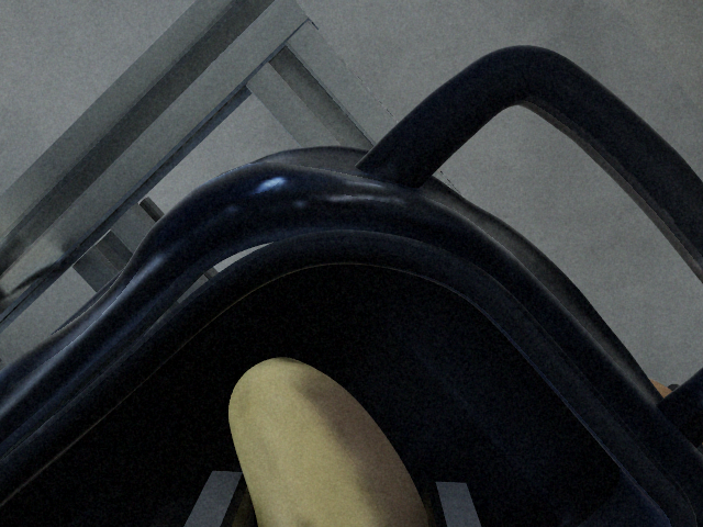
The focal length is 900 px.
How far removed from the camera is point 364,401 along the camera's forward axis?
17.4 cm

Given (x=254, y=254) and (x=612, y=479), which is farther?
(x=612, y=479)

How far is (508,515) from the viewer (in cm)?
17.8

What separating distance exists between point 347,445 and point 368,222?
3.5 cm

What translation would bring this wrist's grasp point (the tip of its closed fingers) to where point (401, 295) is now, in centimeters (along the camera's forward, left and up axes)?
(2.4, -1.2, 4.0)

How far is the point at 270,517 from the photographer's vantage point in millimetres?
132

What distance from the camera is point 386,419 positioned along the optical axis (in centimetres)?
17.4

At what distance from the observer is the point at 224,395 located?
17.4cm

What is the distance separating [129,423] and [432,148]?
3.12 inches

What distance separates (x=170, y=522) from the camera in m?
0.137

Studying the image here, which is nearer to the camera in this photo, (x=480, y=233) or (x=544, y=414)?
(x=480, y=233)

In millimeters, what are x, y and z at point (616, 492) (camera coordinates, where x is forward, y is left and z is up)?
(175, -52, -45)

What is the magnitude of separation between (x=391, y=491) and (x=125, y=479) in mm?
68

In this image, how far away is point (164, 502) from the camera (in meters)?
0.178

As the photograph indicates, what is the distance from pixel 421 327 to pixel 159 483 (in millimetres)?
61

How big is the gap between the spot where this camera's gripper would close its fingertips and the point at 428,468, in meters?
0.036

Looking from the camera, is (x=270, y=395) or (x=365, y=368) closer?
(x=270, y=395)

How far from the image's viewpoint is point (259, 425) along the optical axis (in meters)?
0.132

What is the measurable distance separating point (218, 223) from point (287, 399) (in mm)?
31

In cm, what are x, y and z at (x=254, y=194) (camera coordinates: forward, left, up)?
(14.5, 1.6, 1.1)

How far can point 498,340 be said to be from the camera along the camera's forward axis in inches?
6.73

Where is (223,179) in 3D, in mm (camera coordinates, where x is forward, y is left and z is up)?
(151, 22, 14)

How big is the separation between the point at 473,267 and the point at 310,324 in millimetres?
41

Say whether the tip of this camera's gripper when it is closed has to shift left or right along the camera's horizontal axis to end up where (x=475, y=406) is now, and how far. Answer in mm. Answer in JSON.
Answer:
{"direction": "right", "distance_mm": 26}
